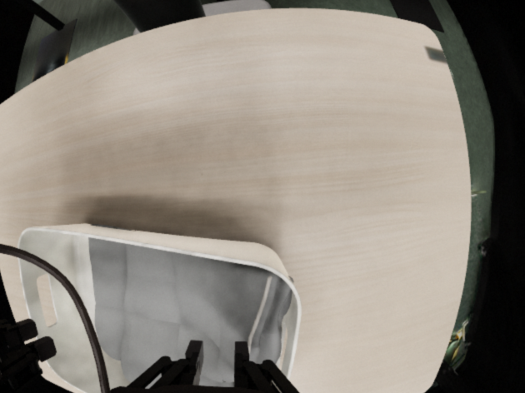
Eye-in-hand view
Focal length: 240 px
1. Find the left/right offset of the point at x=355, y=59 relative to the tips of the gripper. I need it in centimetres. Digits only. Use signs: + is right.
+15.0
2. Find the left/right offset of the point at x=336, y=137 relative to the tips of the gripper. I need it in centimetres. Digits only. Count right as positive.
+11.5
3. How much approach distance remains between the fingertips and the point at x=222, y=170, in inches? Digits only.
3.8
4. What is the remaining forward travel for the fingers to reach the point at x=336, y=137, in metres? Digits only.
0.081
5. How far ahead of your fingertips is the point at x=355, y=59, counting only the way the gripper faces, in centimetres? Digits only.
6.9
